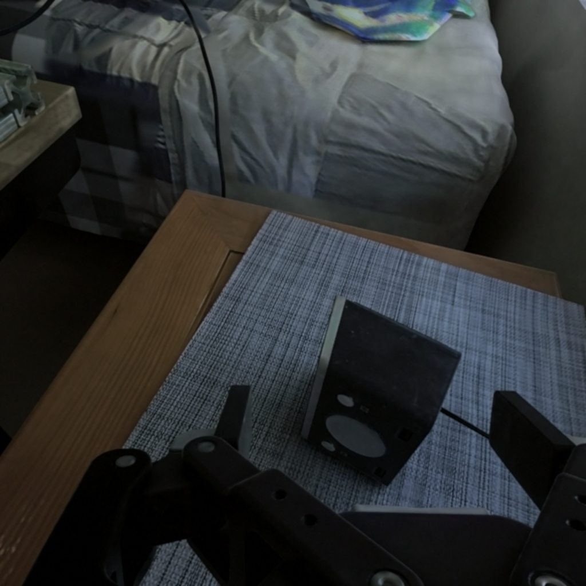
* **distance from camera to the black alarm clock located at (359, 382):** 24.0cm.
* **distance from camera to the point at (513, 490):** 30.6cm.
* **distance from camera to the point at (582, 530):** 8.0cm.
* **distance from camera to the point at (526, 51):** 105.9cm.
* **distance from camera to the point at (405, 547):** 8.3cm.
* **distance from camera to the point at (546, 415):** 34.8cm.
